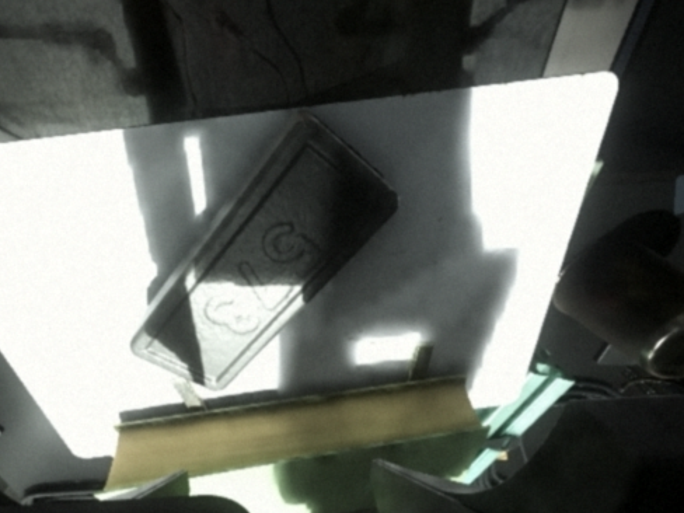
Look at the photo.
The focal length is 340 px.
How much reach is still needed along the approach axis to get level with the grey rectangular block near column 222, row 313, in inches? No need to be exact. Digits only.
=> 1
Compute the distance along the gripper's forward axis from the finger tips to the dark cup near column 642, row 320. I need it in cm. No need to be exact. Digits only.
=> 6
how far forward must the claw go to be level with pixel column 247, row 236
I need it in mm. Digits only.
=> 20
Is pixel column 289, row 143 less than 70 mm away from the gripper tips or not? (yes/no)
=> no
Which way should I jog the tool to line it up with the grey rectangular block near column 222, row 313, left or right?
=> left
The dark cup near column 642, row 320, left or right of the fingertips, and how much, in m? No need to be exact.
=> 0.21 to the right
